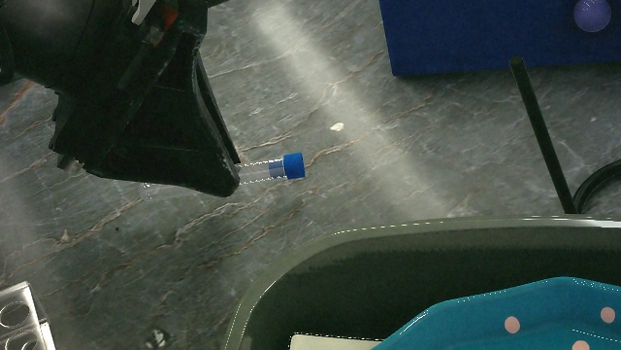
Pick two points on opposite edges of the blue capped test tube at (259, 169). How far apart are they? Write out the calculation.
Actual size ≈ 1.2 cm
Opposite edges: (258, 160), (262, 183)
Apparent size = √((262 - 258)² + (183 - 160)²) = 23 px
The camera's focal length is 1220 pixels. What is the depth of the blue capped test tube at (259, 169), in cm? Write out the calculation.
Distance = focal length × actual size / apparent size = 1220 × 1.2 / 23 = 63.7 cm
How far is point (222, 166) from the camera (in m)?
0.606
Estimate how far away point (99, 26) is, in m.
0.530
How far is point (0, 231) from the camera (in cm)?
66.0
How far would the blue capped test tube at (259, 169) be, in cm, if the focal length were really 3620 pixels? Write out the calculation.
Distance = focal length × actual size / apparent size = 3620 × 1.2 / 23 = 188.9 cm
